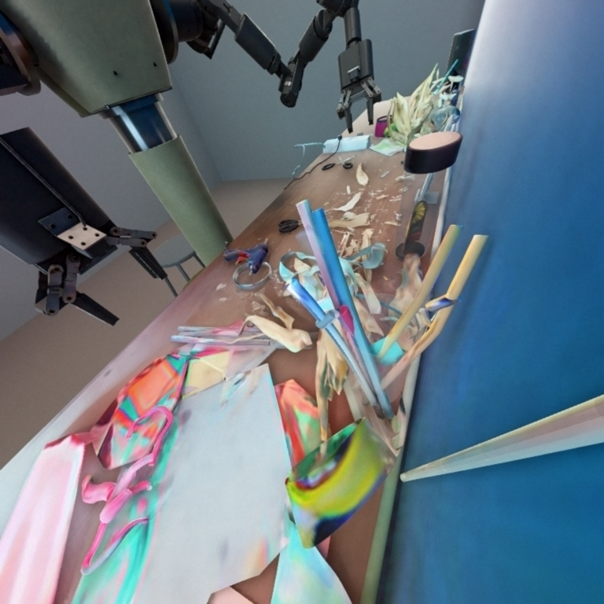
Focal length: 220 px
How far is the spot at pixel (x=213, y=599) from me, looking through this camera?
Roughly 198 mm from the viewpoint.
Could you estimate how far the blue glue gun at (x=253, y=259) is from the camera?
Roughly 477 mm from the viewpoint.
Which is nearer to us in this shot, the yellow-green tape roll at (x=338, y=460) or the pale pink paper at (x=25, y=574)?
Pretty sure it's the yellow-green tape roll.
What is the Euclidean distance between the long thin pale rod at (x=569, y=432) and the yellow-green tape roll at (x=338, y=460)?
approx 181 mm
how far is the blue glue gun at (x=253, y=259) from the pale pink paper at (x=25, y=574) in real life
Around 488 mm.
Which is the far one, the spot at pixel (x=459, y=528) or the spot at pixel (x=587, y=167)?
That's the spot at pixel (x=459, y=528).
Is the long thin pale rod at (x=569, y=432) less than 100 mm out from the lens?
yes
